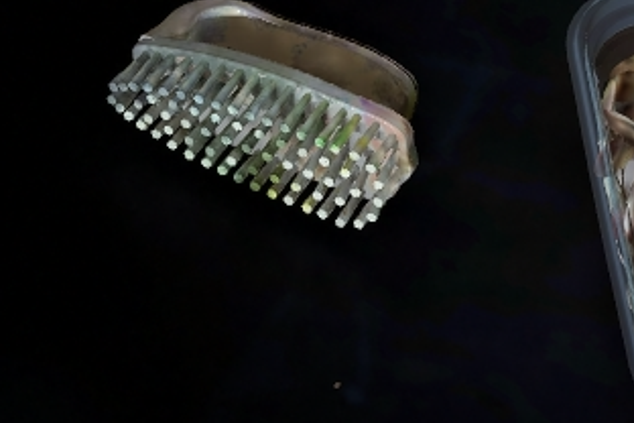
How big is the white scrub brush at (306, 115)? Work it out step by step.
Actual size ~ 10.5 cm
Edge pixels: (138, 41), (416, 164)
Apparent size = sqrt((416 - 138)**2 + (164 - 41)**2) = 304 px
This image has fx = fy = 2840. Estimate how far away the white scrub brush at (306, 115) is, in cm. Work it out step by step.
Distance from the camera = focal length * actual size / apparent size = 2840 * 10.5 / 304 = 98.1 cm
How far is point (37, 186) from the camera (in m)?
0.963
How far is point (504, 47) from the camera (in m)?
1.032
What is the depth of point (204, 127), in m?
0.956
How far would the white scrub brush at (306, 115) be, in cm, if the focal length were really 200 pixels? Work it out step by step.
Distance from the camera = focal length * actual size / apparent size = 200 * 10.5 / 304 = 6.9 cm
